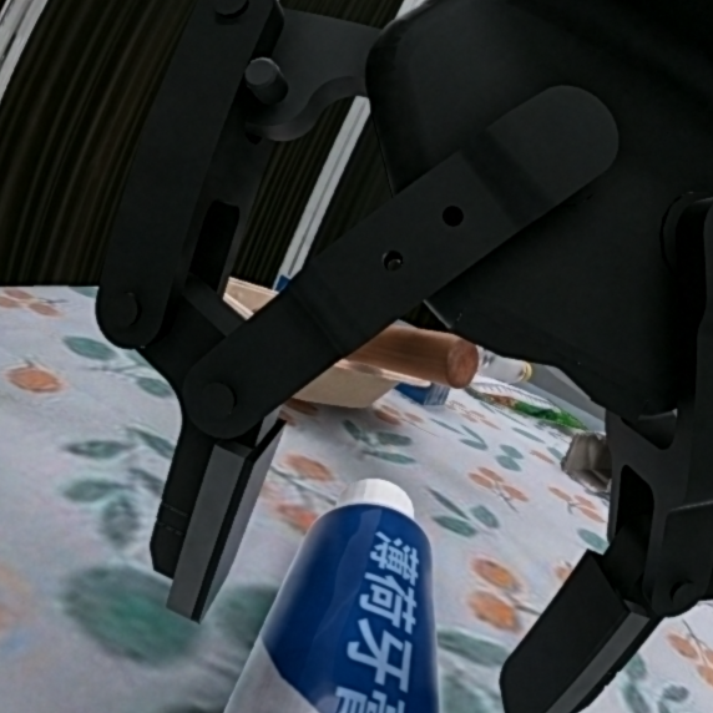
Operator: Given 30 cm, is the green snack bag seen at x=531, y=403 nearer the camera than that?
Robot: No.
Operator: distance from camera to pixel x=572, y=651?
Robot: 7.7 cm.
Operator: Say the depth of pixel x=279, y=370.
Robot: 6.7 cm.
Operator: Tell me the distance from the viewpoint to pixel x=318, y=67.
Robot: 6.8 cm.
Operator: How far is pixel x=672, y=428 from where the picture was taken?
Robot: 7.7 cm.
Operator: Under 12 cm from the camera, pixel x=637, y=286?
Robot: Yes.
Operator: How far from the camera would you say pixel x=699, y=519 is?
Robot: 6.5 cm.
